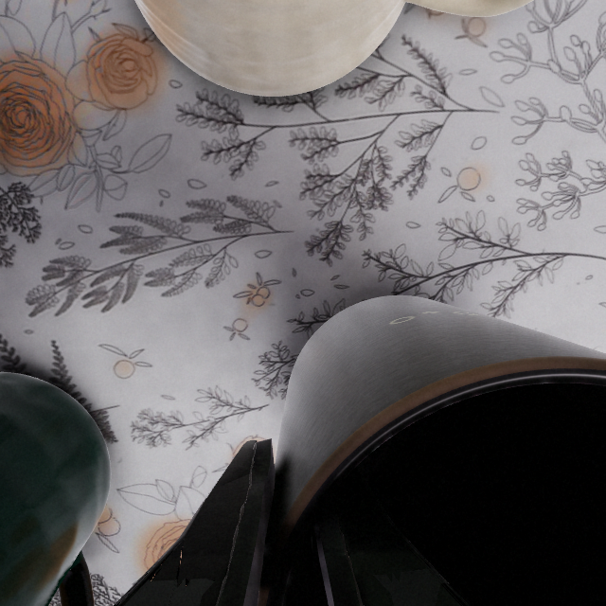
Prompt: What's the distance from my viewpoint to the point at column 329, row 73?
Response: About 15.7 cm.

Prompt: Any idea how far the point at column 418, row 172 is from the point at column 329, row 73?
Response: About 5.1 cm.

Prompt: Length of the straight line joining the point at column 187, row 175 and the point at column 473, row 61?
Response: About 11.7 cm.

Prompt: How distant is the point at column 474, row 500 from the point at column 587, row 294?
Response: About 9.6 cm.

